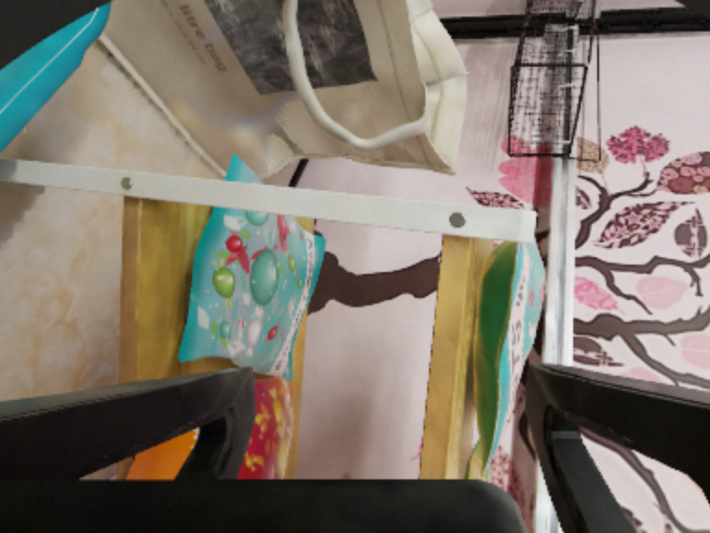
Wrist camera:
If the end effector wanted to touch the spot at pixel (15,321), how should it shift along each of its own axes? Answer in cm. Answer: Left: 28.3 centimetres, down: 5.5 centimetres, forward: 20.3 centimetres.
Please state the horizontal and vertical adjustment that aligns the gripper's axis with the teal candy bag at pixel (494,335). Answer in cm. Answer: Right: 5.1 centimetres, down: 2.5 centimetres.
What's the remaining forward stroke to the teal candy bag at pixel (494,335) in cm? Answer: 10.1 centimetres.
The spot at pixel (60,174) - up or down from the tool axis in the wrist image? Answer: Up.
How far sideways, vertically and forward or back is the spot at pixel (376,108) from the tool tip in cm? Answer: Left: 1.9 centimetres, up: 11.5 centimetres, forward: 35.1 centimetres.
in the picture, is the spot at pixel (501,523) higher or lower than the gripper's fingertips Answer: Lower.
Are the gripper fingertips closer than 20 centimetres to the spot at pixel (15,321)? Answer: No.
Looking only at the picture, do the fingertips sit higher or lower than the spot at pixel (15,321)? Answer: Lower.
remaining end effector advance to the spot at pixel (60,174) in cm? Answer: 13.7 centimetres.
